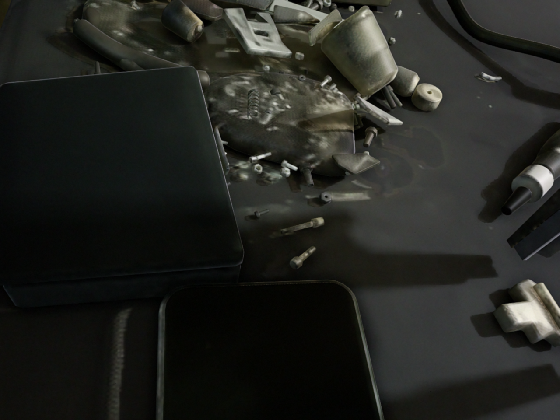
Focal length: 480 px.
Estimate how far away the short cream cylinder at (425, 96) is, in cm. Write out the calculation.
Real span: about 1.7 cm
Endpoints: (414, 91), (439, 103)
Apparent span = sqrt((439 - 414)^2 + (103 - 91)^2) = 28 px
Distance = focal length * real span / apparent span = 480 * 1.7 / 28 = 29.1 cm
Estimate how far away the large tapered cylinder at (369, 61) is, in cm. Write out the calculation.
Real span: about 4.3 cm
Endpoints: (340, 22), (387, 84)
Apparent span = sqrt((387 - 340)^2 + (84 - 22)^2) = 78 px
Distance = focal length * real span / apparent span = 480 * 4.3 / 78 = 26.5 cm
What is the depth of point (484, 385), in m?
0.202
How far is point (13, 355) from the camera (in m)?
0.180
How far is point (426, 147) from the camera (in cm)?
28.3
